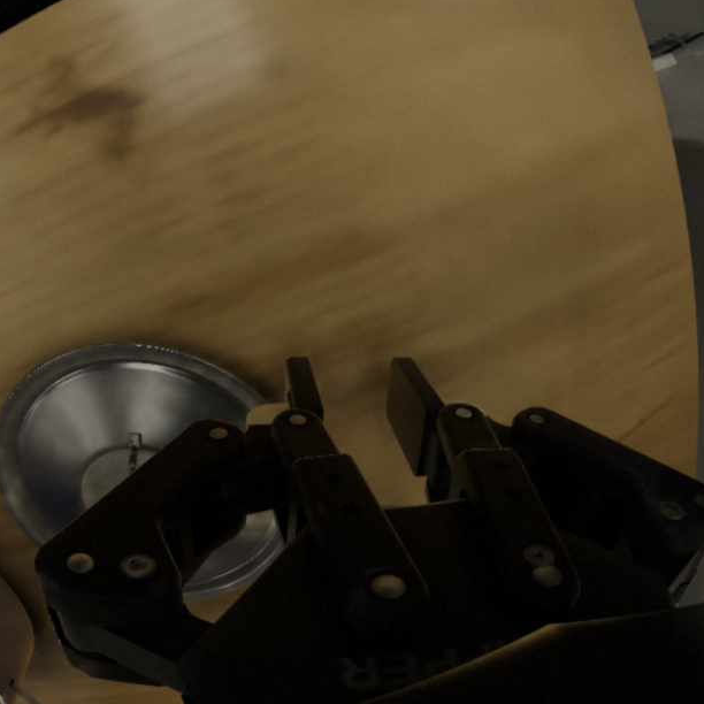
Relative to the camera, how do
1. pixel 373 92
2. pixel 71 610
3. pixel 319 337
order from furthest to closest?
pixel 319 337, pixel 373 92, pixel 71 610

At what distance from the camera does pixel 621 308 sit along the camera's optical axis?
0.651 ft

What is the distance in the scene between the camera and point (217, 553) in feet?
0.662

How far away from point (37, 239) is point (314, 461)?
0.386 ft

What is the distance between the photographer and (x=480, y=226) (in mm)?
174

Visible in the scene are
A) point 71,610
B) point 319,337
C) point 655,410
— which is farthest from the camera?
point 655,410

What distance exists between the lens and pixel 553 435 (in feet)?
0.407

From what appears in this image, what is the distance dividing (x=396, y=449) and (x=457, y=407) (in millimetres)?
71

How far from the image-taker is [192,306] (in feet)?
0.548

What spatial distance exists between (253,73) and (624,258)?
0.150 meters

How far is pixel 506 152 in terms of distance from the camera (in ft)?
0.545

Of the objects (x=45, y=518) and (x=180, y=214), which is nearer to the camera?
(x=180, y=214)

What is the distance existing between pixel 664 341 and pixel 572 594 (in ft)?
0.574

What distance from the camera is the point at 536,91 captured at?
0.160 m

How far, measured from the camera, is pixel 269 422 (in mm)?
134

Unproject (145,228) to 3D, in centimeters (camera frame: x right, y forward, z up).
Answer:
(-6.3, 15.5, 3.7)

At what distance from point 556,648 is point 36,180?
17.2cm

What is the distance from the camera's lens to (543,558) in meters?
0.079

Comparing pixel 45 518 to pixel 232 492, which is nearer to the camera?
pixel 232 492

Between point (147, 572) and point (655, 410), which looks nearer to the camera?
point (147, 572)

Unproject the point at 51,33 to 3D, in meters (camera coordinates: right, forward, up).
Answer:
(-0.090, 0.125, 0.095)

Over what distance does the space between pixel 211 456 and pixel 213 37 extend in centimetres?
11.8

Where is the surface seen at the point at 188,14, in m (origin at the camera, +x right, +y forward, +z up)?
(-0.046, 0.132, 0.099)
